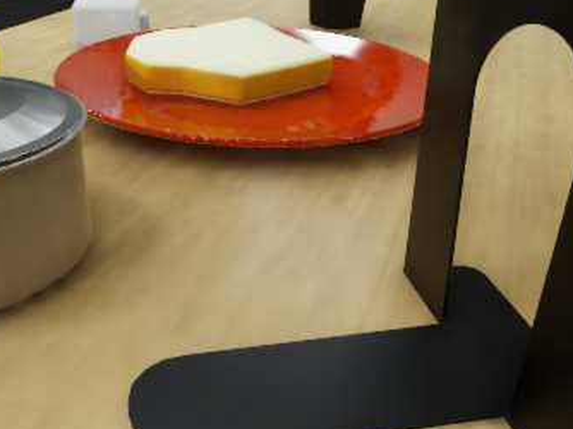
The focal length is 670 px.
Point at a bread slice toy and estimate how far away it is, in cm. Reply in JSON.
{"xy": [251, 59], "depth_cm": 43.4}
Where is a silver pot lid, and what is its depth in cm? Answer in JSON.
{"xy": [19, 115], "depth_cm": 24.0}
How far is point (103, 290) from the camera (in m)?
0.257
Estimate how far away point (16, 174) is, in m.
0.220
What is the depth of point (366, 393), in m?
0.211
